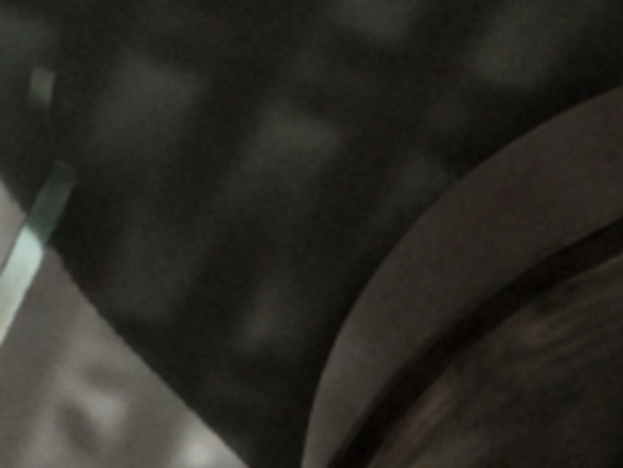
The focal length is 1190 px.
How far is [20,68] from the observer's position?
0.428 feet

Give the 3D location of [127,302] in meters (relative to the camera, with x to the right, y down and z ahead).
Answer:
(-0.021, 0.008, 0.142)

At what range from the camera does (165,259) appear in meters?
0.139

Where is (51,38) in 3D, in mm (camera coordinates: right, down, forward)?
(-28, -21, 129)

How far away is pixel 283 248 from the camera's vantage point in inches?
5.44

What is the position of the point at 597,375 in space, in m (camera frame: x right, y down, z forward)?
(0.018, 0.009, 0.074)

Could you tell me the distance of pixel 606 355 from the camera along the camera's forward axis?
0.246 feet

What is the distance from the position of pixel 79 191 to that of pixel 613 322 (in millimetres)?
75

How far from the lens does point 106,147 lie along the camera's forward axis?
0.134 metres

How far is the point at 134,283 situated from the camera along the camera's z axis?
0.141 m

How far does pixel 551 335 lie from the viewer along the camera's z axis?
8.1 cm

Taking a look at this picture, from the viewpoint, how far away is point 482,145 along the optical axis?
0.132 m

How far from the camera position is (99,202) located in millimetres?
137
